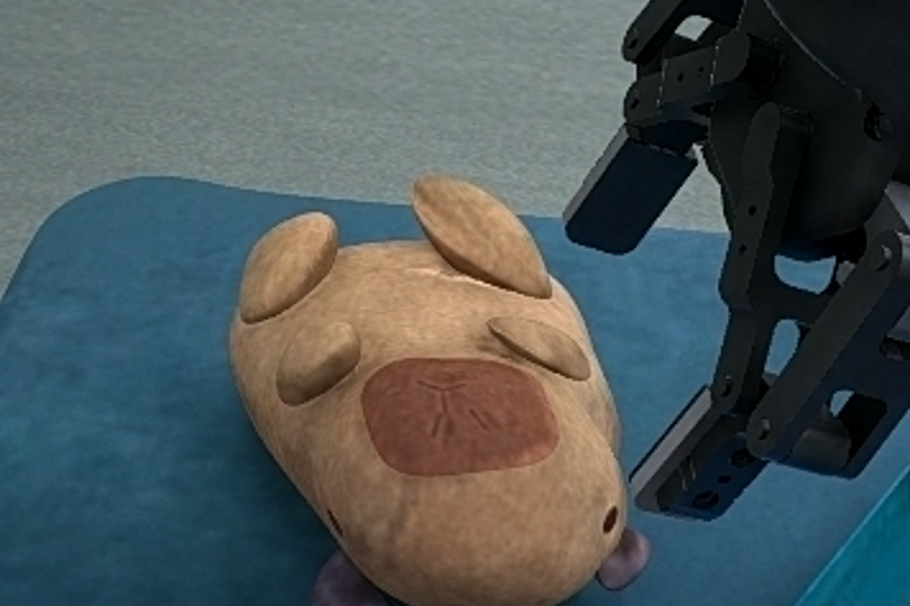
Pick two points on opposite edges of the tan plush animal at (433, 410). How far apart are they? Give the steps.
Actual size ≈ 13.5 cm
Edges: (276, 461), (597, 358)
Size in pixels = √((597 − 276)² + (461 − 358)²) = 337 px
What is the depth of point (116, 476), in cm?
75.5
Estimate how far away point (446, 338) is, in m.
0.698
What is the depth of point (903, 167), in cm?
38.3
